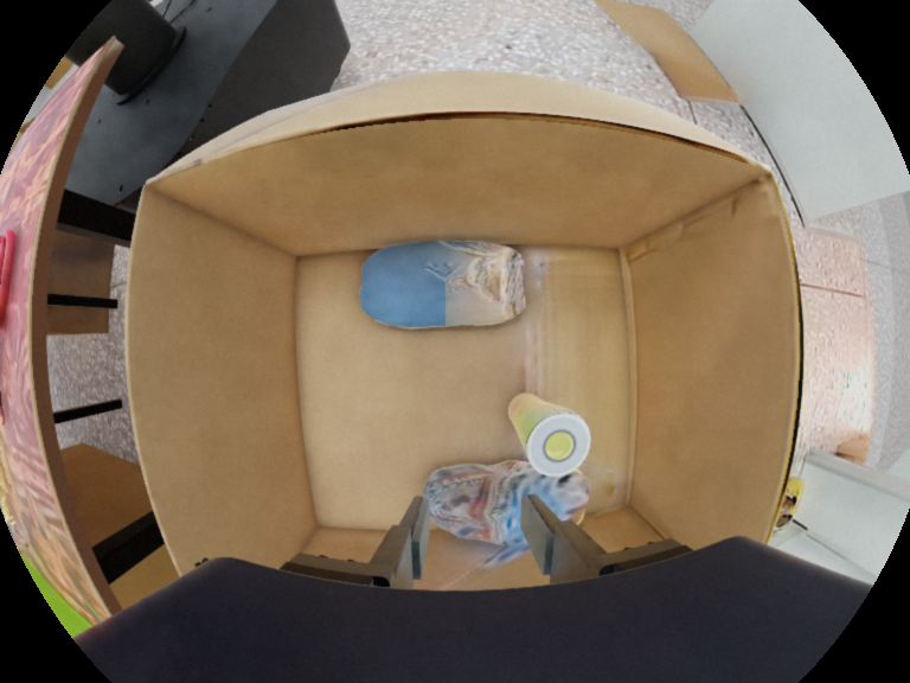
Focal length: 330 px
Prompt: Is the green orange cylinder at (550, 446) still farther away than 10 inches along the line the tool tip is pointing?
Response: no

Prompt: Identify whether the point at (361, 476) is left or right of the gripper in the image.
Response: left

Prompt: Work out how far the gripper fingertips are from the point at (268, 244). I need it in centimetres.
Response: 38.8 centimetres

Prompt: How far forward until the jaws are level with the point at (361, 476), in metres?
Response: 0.320 metres

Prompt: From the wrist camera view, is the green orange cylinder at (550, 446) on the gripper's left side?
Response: no

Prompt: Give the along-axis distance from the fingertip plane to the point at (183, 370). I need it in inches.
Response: 2.6 inches

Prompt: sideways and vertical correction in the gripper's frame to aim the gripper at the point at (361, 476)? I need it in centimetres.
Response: 14.9 centimetres to the left, then 7.6 centimetres down

